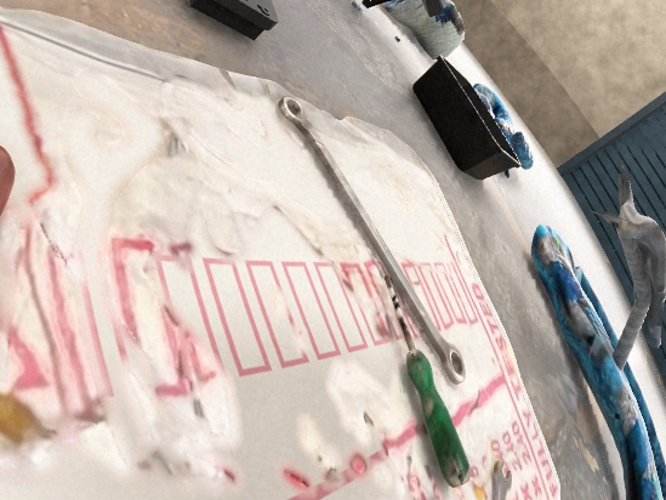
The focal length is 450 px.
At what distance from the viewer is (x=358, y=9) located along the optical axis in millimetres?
639

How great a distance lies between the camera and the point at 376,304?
0.267 m

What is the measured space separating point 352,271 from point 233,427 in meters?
0.130

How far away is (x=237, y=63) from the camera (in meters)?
0.292

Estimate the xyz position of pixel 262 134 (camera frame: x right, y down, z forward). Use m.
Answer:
(-0.042, -0.069, 0.261)

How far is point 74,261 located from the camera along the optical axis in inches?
5.38

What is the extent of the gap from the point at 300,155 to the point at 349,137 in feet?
0.268

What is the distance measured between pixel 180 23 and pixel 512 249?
48.7cm

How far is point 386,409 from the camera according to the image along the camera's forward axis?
0.748ft

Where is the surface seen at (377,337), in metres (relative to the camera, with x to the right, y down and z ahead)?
(0.025, 0.050, 0.253)

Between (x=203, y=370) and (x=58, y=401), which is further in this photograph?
(x=203, y=370)

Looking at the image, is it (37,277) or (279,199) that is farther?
(279,199)

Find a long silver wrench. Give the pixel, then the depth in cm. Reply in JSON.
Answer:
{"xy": [416, 308], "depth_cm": 28.8}

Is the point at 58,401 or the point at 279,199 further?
the point at 279,199

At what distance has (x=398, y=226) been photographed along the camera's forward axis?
0.339 metres

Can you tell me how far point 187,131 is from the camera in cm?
21.1

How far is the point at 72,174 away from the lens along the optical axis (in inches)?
5.84

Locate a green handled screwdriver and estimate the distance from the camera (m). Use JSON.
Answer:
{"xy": [433, 407], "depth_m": 0.238}

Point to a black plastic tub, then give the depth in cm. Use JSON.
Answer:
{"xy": [483, 142], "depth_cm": 52.2}

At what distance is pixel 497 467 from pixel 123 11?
38.1cm
